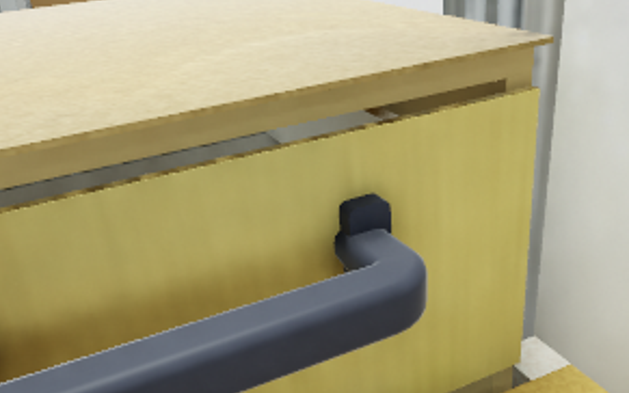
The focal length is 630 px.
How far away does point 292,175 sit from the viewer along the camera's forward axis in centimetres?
27.5

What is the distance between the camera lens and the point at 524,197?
337mm

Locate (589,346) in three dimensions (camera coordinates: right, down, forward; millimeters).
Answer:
(169, 92, 377)

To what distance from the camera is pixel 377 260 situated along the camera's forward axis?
260 mm

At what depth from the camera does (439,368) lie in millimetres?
357

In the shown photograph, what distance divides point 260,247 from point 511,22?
19.3cm

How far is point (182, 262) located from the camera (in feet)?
0.878

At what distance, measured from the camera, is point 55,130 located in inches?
9.04

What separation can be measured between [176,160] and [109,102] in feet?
1.086

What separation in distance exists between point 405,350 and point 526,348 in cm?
12.0

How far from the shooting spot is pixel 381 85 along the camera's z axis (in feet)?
0.935

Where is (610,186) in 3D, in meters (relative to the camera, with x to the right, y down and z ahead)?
(0.159, -0.005, 0.334)

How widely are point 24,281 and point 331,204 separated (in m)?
0.130

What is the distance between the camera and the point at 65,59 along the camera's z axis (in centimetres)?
35.4

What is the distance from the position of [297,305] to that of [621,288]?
20.9 cm

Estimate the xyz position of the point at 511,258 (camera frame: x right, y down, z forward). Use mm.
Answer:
(111, 35, 349)

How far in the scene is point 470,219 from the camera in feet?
1.070
